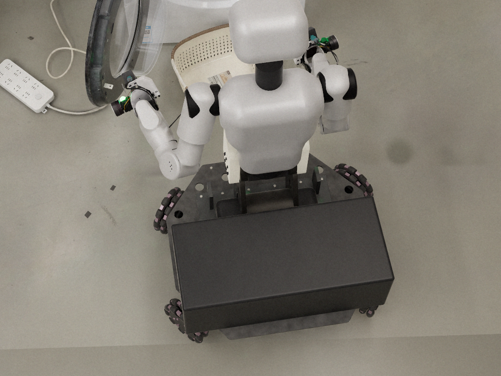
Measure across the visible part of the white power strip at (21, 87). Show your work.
Physical size ≈ 9.2 cm
Edges: (15, 97), (31, 75)
Apparent size = √((31 - 15)² + (97 - 75)²) = 27 px
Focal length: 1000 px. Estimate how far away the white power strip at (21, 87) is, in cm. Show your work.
Distance from the camera = focal length · physical size / apparent size = 1000 · 9.2 / 27 = 340.7 cm
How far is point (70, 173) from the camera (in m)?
3.275
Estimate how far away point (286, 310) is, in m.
2.760
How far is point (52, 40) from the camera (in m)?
3.546
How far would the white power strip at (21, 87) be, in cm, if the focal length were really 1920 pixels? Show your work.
Distance from the camera = focal length · physical size / apparent size = 1920 · 9.2 / 27 = 654.2 cm
